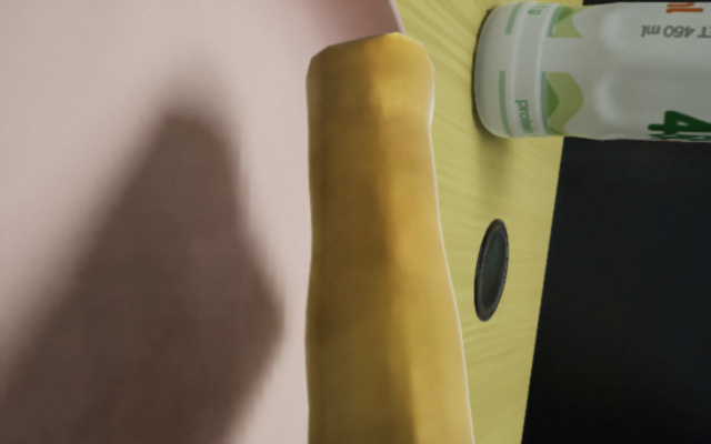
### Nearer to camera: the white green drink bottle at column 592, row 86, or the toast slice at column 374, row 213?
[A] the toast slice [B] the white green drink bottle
[A]

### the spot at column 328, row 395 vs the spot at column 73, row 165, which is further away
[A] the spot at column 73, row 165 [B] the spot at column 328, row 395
[A]

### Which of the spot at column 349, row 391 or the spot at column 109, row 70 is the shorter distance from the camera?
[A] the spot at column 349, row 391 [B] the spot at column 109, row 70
[A]

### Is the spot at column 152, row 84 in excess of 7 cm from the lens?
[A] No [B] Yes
[B]

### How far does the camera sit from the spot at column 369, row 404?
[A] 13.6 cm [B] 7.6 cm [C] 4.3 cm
[B]

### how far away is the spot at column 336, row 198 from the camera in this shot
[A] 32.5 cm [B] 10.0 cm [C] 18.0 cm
[B]

